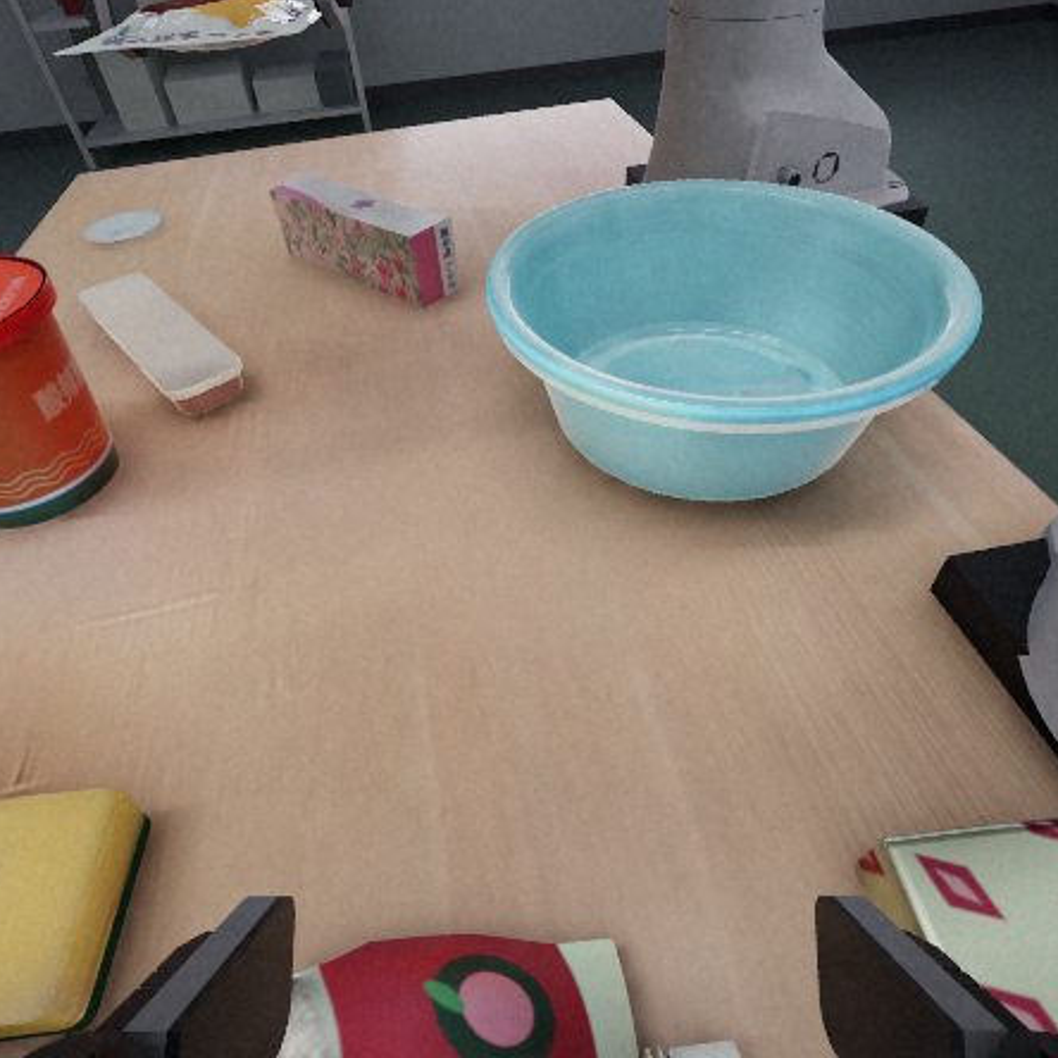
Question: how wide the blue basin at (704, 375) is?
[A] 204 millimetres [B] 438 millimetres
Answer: A

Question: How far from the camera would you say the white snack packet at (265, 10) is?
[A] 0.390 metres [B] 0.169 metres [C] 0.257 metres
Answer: C

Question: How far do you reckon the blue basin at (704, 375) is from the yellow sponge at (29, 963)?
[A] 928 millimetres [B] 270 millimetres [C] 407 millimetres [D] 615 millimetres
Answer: C

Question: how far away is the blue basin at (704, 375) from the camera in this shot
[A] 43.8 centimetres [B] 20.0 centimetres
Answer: A

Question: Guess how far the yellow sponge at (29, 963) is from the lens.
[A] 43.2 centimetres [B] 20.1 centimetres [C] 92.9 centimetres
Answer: B

